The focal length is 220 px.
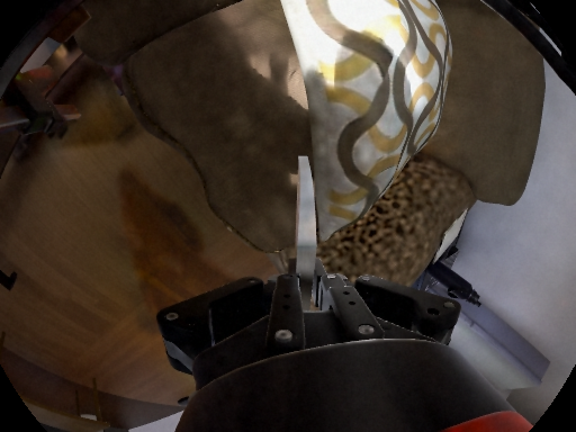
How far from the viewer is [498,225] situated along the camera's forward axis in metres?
0.768

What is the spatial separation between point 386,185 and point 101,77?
34.99 inches

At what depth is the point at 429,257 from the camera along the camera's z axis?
51.6 cm

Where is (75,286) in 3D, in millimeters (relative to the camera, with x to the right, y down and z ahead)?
(-1016, 337, 684)

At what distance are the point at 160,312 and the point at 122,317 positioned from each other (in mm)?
1303

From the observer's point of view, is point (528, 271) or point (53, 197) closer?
point (53, 197)

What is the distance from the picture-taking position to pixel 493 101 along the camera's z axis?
329 mm

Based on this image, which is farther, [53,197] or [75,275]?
[75,275]

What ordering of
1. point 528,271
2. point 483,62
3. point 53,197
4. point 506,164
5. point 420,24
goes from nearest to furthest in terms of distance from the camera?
1. point 420,24
2. point 483,62
3. point 506,164
4. point 53,197
5. point 528,271

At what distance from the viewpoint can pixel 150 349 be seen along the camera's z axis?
1.103 meters

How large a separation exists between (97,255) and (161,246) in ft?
1.040

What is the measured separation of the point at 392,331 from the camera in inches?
2.64

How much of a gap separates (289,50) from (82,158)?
77.2cm

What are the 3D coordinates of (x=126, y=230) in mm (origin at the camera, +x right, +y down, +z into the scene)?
(-666, 58, 752)

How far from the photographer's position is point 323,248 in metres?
0.546

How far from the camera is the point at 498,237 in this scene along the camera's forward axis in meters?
0.798

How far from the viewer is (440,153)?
0.538m
